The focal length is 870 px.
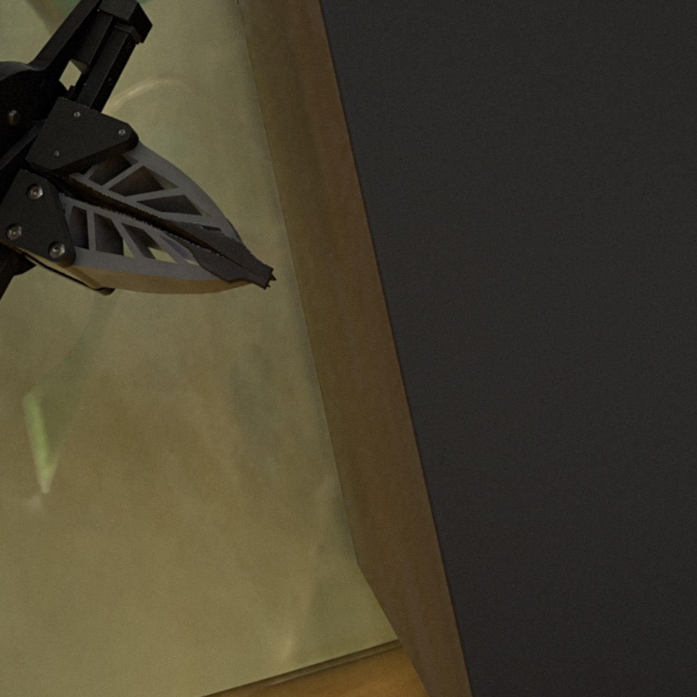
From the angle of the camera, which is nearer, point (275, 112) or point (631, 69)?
point (631, 69)

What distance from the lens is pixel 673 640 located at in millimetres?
210

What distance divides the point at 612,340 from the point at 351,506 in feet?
1.015

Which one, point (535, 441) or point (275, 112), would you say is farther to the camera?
point (275, 112)

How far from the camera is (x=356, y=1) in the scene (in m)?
0.221

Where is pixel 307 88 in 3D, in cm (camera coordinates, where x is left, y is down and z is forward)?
(1.3, -8.5, 28.6)

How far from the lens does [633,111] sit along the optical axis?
22.6 centimetres

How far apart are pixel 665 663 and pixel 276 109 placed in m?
0.334

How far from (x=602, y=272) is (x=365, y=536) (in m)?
0.254

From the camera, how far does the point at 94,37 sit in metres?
0.314

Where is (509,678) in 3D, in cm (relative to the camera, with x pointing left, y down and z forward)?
(-3.8, 7.7, 20.4)

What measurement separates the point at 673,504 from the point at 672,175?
0.274 feet

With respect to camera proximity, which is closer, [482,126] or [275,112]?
[482,126]

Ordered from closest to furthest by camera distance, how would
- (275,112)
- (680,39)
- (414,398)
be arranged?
(414,398), (680,39), (275,112)

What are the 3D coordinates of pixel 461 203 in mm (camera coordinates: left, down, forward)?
(-28, -36, 217)

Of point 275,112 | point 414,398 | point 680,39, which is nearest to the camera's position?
point 414,398

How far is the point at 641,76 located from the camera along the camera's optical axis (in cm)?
22.7

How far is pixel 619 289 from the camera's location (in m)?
0.219

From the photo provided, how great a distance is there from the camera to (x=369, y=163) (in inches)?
8.51

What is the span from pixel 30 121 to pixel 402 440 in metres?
0.178

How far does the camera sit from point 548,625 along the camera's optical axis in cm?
20.7

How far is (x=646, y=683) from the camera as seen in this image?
0.208 meters

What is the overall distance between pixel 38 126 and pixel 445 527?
0.657 ft
